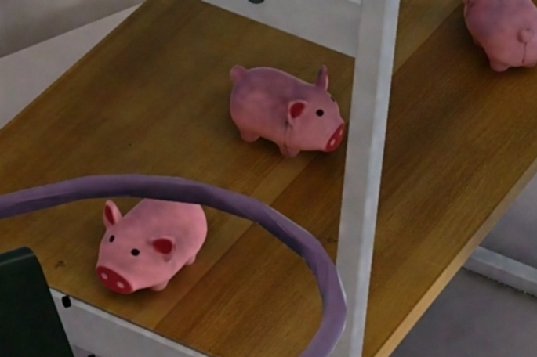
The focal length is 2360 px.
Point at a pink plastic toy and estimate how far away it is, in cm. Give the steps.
Position in the image: (137, 261)
Opposite edges: (101, 242), (196, 253)
Apparent span = √((196 - 101)² + (253 - 242)²) = 96 px
Real span ≈ 3.8 cm
Depth = focal length × real span / apparent span = 2360 × 3.8 / 96 = 93.4 cm
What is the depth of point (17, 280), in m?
0.627
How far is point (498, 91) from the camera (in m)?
1.014
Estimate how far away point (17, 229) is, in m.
0.926
